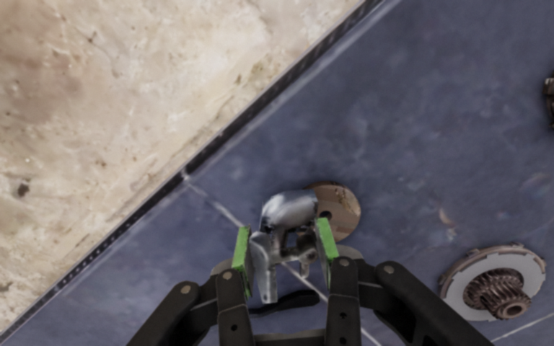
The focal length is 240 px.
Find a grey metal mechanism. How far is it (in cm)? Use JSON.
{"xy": [296, 218], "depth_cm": 17.8}
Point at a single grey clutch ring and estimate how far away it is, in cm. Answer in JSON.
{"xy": [535, 278], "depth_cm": 25.9}
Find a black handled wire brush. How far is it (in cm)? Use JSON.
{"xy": [295, 298], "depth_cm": 26.3}
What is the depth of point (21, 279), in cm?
49.4
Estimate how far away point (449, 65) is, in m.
0.18
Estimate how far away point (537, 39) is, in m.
0.17
